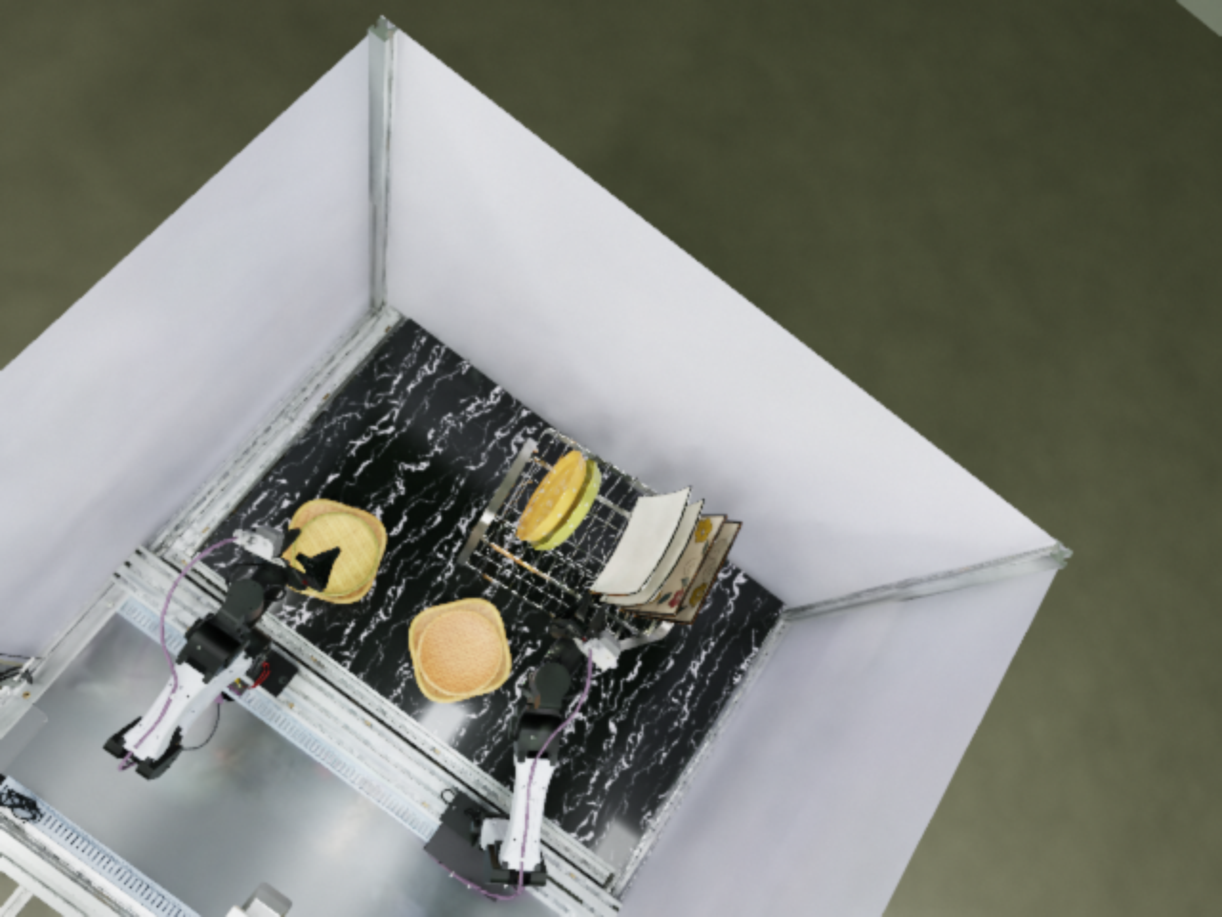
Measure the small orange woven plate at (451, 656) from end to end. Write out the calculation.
Physical size: about 18.3 cm
Opposite edges: (416, 652), (503, 652)
Size in the image = 503 - 416 = 87 px
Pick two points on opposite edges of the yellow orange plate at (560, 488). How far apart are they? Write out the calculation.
Physical size: about 18.6 cm
Opposite edges: (524, 540), (582, 454)
Size in the image = sqrt((582 - 524)^2 + (540 - 454)^2) = 104 px
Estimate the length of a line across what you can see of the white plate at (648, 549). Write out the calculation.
Physical size: about 21.9 cm
Opposite edges: (613, 596), (669, 493)
Size in the image = sqrt((669 - 613)^2 + (596 - 493)^2) = 117 px
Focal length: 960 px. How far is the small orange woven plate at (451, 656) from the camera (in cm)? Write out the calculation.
Depth = focal length * physical size / size in the image = 960 * 18.3 / 87 = 201.9 cm
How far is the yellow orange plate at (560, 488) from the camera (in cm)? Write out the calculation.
Depth = focal length * physical size / size in the image = 960 * 18.6 / 104 = 171.7 cm
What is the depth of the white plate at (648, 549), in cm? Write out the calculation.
Depth = focal length * physical size / size in the image = 960 * 21.9 / 117 = 179.7 cm
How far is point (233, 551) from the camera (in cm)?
201.1
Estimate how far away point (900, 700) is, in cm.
155.4
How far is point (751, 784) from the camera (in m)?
1.856
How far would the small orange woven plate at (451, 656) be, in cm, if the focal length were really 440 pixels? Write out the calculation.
Depth = focal length * physical size / size in the image = 440 * 18.3 / 87 = 92.6 cm
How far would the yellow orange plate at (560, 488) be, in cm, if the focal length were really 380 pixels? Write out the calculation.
Depth = focal length * physical size / size in the image = 380 * 18.6 / 104 = 68.0 cm
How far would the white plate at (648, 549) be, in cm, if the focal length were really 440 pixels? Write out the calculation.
Depth = focal length * physical size / size in the image = 440 * 21.9 / 117 = 82.4 cm
